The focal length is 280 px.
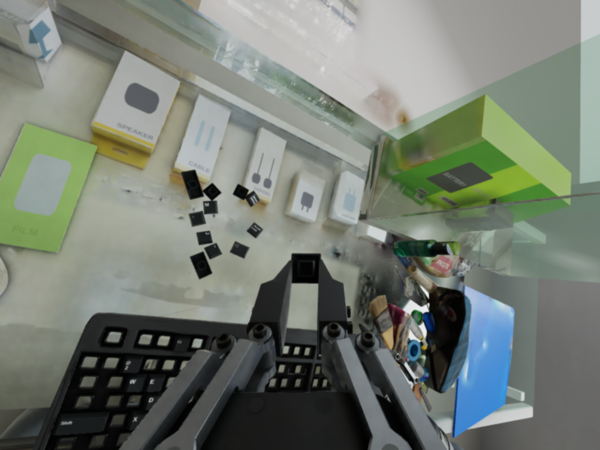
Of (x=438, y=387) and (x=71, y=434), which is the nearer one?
(x=71, y=434)

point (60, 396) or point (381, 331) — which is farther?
point (381, 331)

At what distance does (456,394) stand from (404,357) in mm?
252

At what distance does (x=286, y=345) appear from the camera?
0.416 meters

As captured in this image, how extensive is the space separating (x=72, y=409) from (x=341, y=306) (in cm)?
34.3

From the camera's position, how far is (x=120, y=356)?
322 mm

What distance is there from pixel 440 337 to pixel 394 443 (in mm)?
594

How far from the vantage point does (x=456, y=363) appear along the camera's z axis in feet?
1.856

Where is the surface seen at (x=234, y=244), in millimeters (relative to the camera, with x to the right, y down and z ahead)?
(-92, 28, 403)

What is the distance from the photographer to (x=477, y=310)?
0.700 meters

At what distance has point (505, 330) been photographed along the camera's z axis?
2.517 feet

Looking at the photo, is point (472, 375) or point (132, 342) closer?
point (132, 342)

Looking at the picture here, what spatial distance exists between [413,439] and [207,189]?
371 millimetres

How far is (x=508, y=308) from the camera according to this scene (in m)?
0.782

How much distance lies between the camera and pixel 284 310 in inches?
5.14

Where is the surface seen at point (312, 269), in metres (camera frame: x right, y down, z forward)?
(0.008, 0.027, 0.164)

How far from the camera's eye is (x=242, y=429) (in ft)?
0.257

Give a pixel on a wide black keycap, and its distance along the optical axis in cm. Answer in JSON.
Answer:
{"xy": [191, 188], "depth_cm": 37.8}

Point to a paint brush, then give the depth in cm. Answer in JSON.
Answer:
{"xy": [383, 326], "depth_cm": 51.0}
